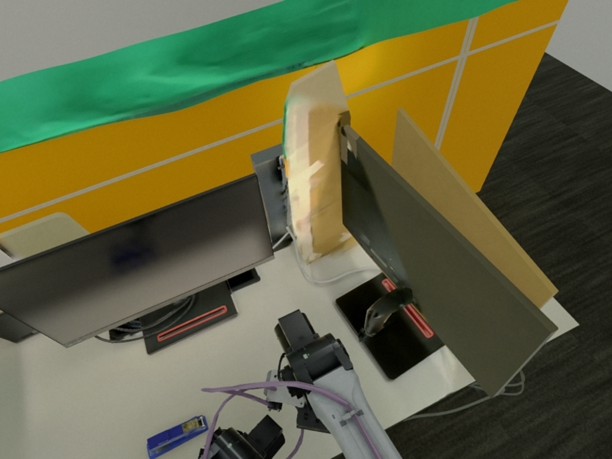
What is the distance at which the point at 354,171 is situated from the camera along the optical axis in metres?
0.793

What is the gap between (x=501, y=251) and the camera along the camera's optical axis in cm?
58.4

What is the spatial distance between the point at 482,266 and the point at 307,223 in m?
0.430

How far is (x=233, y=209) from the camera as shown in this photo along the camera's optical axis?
72.5 cm

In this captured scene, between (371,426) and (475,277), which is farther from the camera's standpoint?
(475,277)

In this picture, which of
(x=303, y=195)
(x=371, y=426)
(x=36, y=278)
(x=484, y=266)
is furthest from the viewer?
(x=303, y=195)

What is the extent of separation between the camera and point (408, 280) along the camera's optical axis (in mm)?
809

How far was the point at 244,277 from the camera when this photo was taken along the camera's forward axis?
1.023 meters

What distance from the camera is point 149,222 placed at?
0.656 meters

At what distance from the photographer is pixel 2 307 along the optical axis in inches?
25.71

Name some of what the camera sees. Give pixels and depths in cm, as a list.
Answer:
- blue stapler (165, 440): 76.3 cm
- black monitor (484, 330): 65.6 cm

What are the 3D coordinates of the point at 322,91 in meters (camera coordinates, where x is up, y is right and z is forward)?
(0.257, 0.030, 0.716)

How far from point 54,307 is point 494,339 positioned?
78.7cm

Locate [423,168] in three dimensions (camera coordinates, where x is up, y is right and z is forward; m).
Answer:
(0.116, 0.222, 0.731)

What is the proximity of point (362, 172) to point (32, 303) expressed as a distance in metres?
0.653

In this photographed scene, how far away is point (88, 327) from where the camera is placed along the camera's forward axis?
802mm

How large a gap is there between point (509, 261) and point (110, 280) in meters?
0.690

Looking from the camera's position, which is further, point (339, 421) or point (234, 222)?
point (234, 222)
